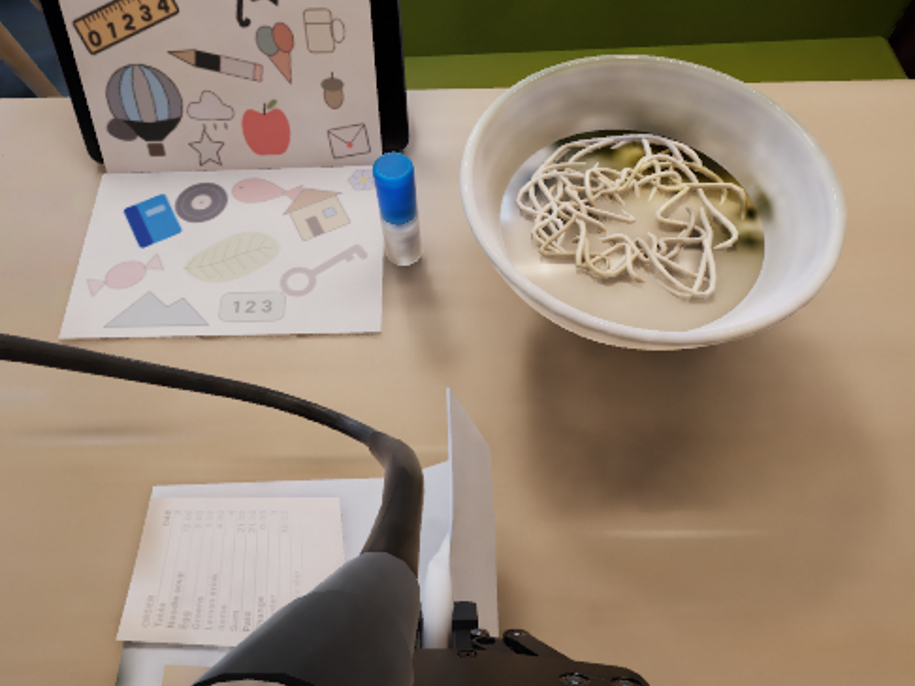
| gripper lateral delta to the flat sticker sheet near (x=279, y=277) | 12.0cm to the left |
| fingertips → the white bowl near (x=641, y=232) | 25.5cm |
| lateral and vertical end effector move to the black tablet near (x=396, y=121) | 4.0cm to the left, 31.0cm up |
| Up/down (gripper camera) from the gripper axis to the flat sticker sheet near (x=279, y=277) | up |
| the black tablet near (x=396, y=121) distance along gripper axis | 22.2cm |
